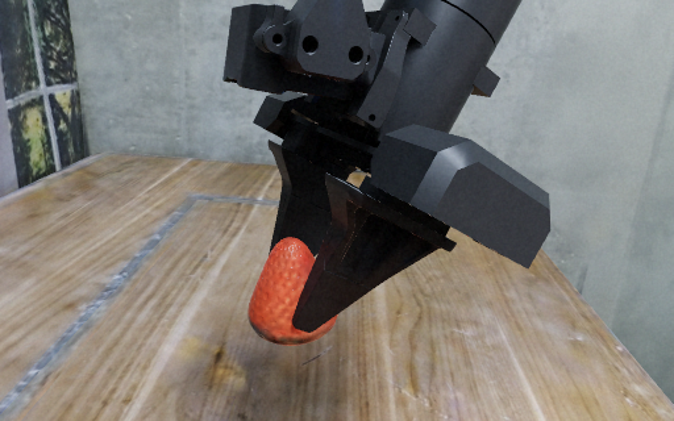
Operator: Quick one: depth of the red fruit at pixel column 287, row 283 (cm)? Just the number.
Robot: 24.1
Operator: Depth-wise, pixel column 42, row 163 or pixel column 158, row 357: which comes first?
Robot: pixel column 158, row 357
Operator: If I drew a straight line from the red fruit at pixel column 287, row 283 to pixel column 444, row 15, how long would it be (cm)? Just the number.
Robot: 13.6
